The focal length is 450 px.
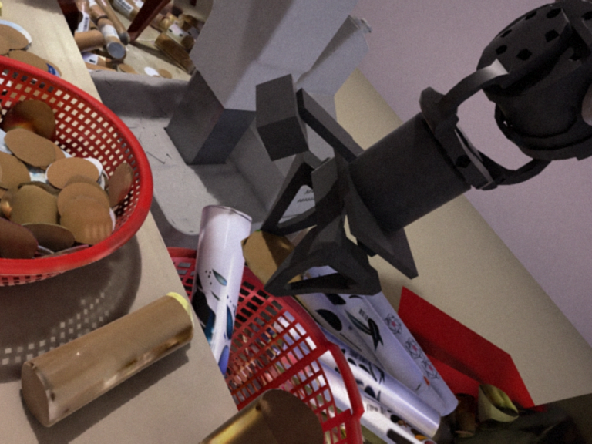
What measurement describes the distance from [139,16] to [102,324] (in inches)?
57.73

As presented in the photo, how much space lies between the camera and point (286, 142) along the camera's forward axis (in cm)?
24.3

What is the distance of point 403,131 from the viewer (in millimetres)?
272

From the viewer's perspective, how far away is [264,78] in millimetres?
898

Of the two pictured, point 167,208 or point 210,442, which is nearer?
point 210,442

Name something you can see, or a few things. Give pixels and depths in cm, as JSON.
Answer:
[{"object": "brown tube", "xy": [92, 354], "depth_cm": 40.4}]

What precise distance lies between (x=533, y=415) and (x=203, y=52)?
1276 mm

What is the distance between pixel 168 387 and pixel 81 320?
0.116 metres

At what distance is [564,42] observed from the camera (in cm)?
21.9

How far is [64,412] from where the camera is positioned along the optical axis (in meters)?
0.377

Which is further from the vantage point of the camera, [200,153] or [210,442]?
[200,153]

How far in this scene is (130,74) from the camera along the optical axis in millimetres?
1127

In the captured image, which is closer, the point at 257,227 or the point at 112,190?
the point at 112,190

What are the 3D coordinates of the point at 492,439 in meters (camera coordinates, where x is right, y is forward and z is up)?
(0.553, 1.279, -0.613)

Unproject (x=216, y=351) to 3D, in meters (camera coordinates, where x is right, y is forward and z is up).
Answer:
(-0.119, 0.676, -0.194)

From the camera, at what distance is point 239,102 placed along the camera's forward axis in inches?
36.10

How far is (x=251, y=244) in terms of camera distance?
1.144 feet

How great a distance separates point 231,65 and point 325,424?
0.680m
